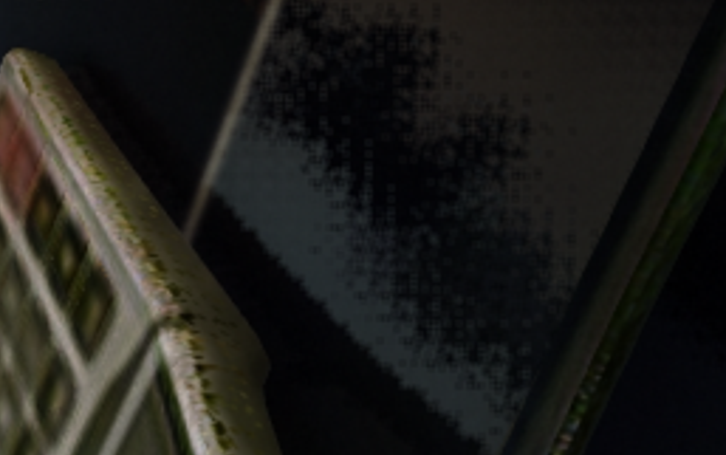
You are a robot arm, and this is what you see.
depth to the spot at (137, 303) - 236 millimetres.
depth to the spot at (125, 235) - 248 millimetres.
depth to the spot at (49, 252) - 269 millimetres.
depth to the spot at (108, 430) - 234 millimetres.
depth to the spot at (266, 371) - 232 millimetres.
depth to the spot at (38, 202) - 276 millimetres.
